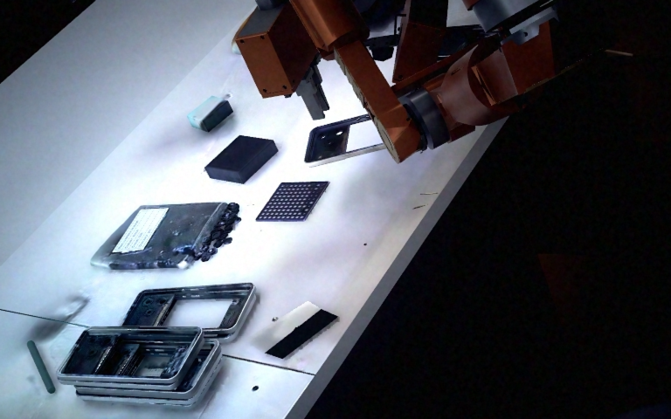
Estimate the camera's range to the black box @ (x=234, y=156). Report lengths in m.
1.58m
Tell me which of the point at (x=370, y=365) and the point at (x=592, y=73) sits nearer to the lens.
The point at (x=592, y=73)
What is the distance between the camera and the point at (x=597, y=127)? Report lengths in m.
1.60m
Which is nearer in depth, the point at (x=335, y=100) or the point at (x=629, y=374)?
The point at (x=335, y=100)
